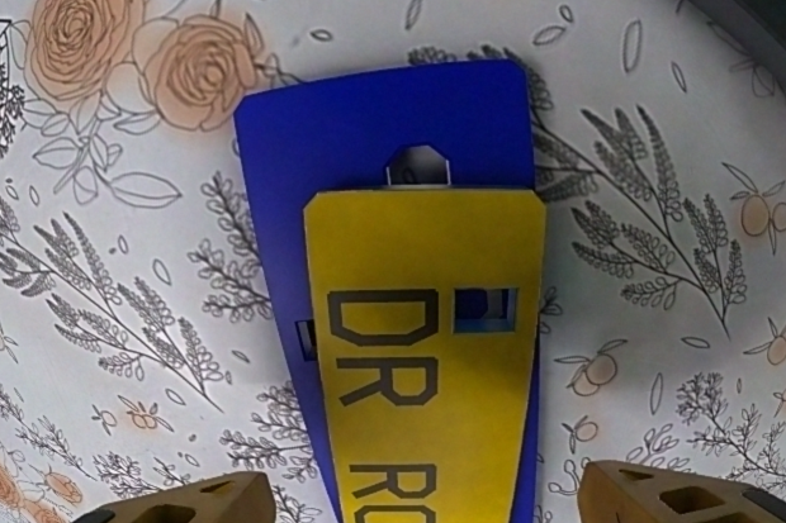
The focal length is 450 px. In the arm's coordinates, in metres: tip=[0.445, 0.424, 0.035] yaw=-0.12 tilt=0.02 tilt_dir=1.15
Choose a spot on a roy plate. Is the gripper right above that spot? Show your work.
Roy plate: pixel (388, 333)
Going straight down, the gripper lands at: (427, 458)
Offset right in the image ≈ -0.008 m
Offset up in the image ≈ 0.033 m
Image right, in the arm's axes = (cos(yaw), sin(yaw)) = (cos(-0.12), sin(-0.12)) = (0.993, -0.120)
Image up, in the arm's axes = (-sin(yaw), cos(yaw)) = (0.120, 0.993)
Move = offset right × image right + offset up × image up = -0.008 × (0.993, -0.120) + 0.033 × (0.120, 0.993) = (-0.004, 0.034) m
Goal = tip + move = (0.445, 0.424) + (-0.004, 0.034) = (0.441, 0.458) m
Distance to move = √((-0.004)² + 0.034²) = 0.034 m
Lined up (within 0.02 m)? 0.034 ≥ 0.02, so no
